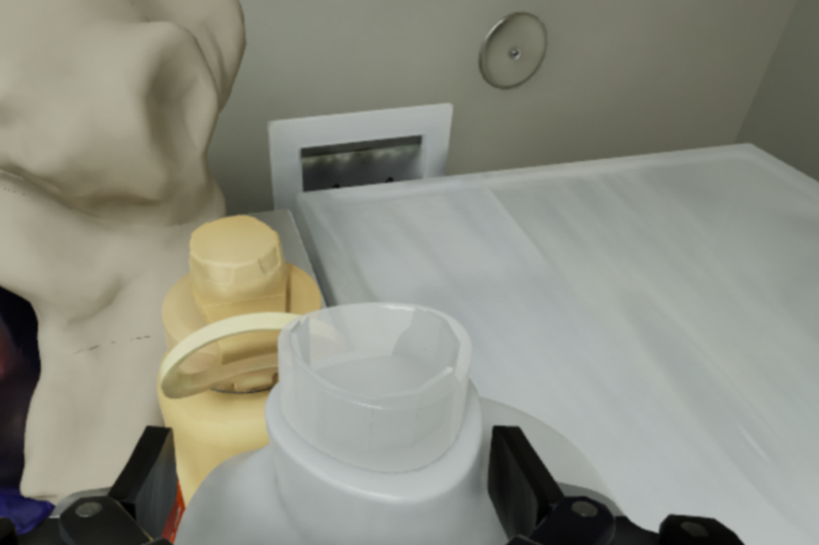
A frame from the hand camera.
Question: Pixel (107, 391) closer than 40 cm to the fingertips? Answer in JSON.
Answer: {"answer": true}

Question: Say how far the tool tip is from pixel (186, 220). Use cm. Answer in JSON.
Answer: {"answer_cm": 18.5}

